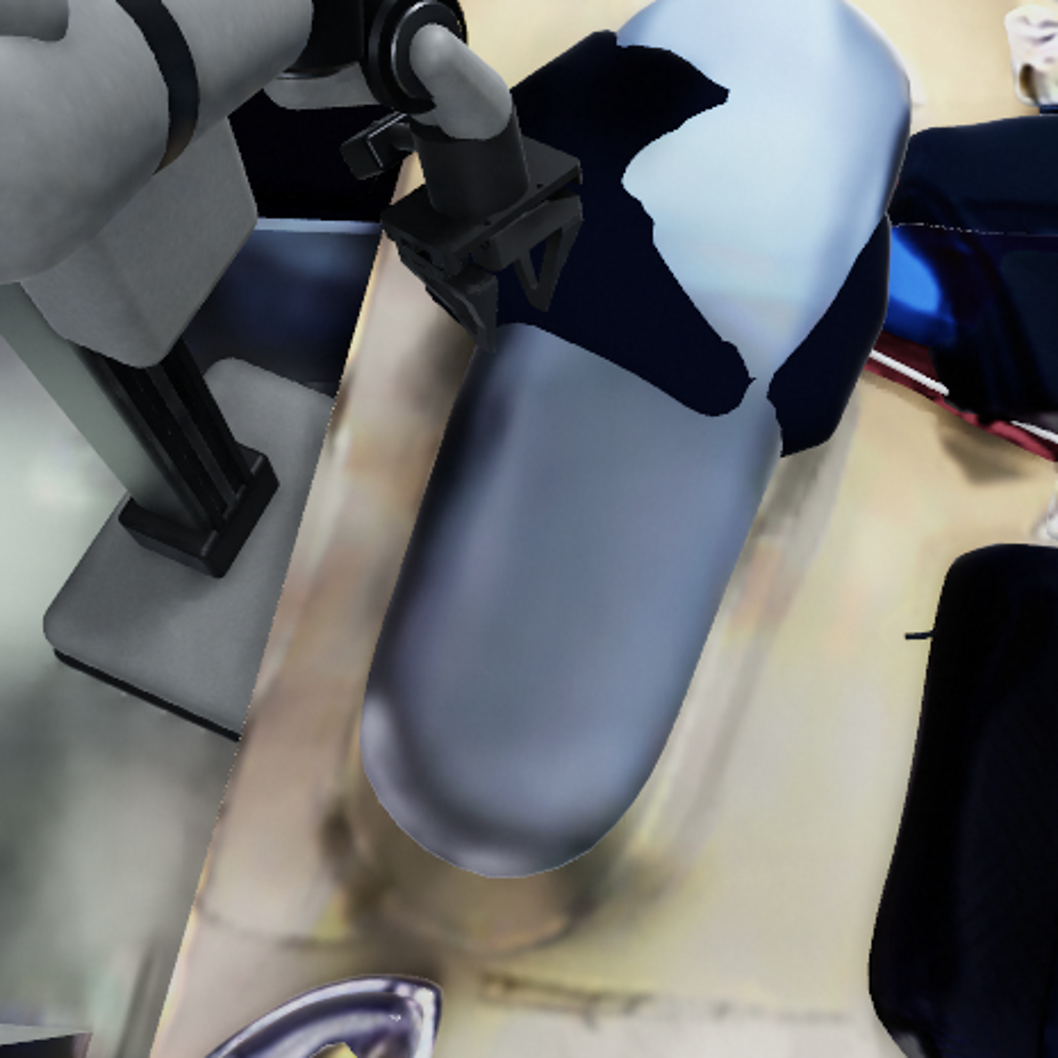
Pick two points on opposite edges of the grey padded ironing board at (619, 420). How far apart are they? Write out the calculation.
Actual size ≈ 22.6 cm
Edges: (471, 359), (768, 481)
Size in pixels = √((768 - 471)² + (481 - 359)²) = 321 px
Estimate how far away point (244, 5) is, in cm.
32.6
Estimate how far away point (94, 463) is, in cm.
153.9
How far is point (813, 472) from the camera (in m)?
0.791
